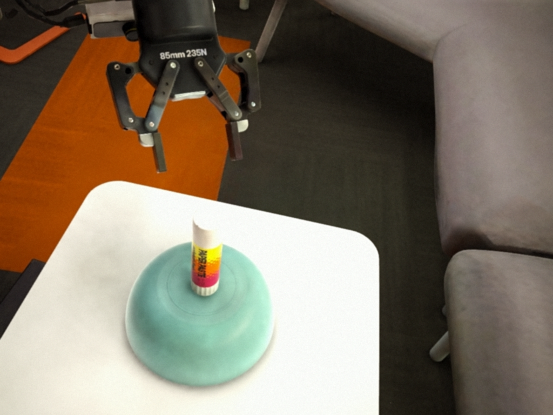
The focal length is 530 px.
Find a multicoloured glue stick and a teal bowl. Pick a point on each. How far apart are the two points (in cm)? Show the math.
Multicoloured glue stick: pixel (204, 272), depth ≈ 52.0 cm
Teal bowl: pixel (229, 322), depth ≈ 54.2 cm
Gap in the image plane ≈ 5.8 cm
Depth gap = 54.2 - 52.0 = 2.2 cm
Straight-line distance = sqrt(gap in the image plane^2 + depth gap^2) = sqrt(5.8^2 + 2.2^2) = 6.2 cm
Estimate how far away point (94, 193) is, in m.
0.711
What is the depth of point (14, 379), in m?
0.541
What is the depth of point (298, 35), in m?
2.198
